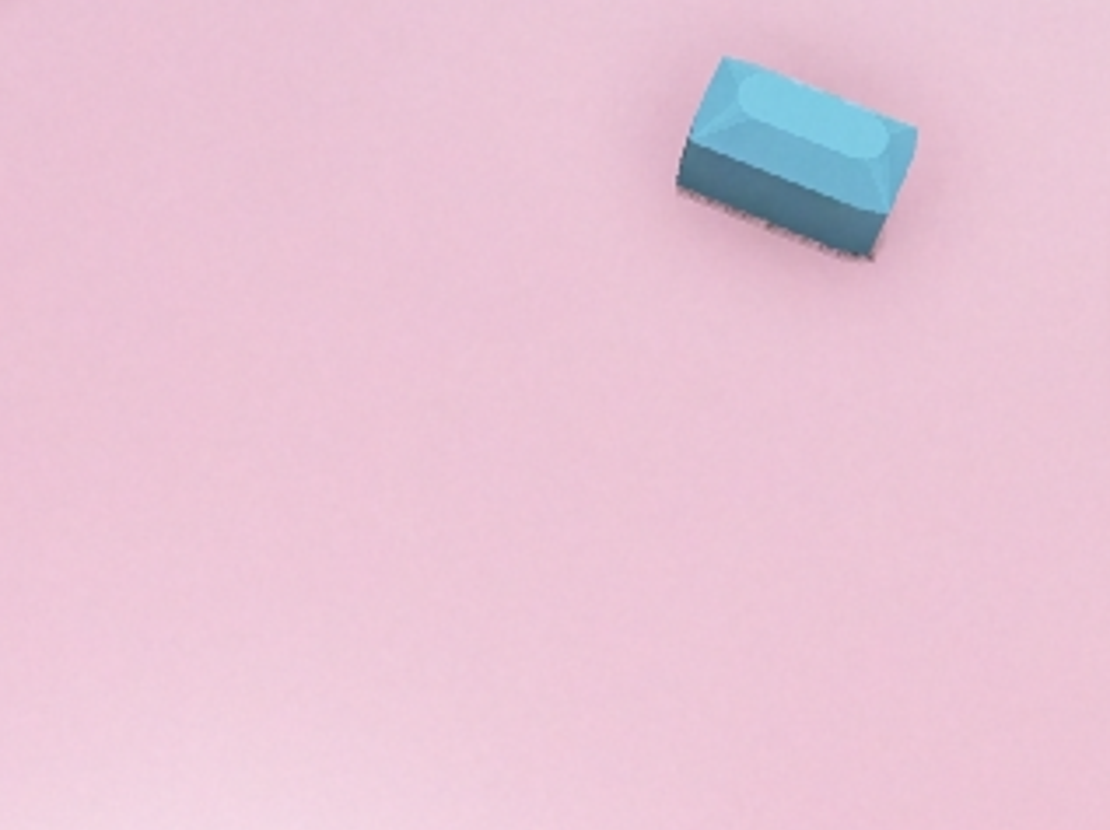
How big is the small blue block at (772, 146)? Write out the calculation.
Physical size ≈ 1.5 cm
Endpoints: (695, 115), (895, 195)
Size in the image = √((895 − 695)² + (195 − 115)²) = 215 px
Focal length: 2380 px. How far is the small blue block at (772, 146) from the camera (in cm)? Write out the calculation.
Depth = focal length × physical size / size in the image = 2380 × 1.5 / 215 = 16.6 cm
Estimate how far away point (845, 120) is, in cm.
16.2
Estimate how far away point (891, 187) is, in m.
0.162
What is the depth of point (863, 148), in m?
0.161
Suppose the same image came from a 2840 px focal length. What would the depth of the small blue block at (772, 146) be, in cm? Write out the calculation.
Depth = focal length × physical size / size in the image = 2840 × 1.5 / 215 = 19.8 cm
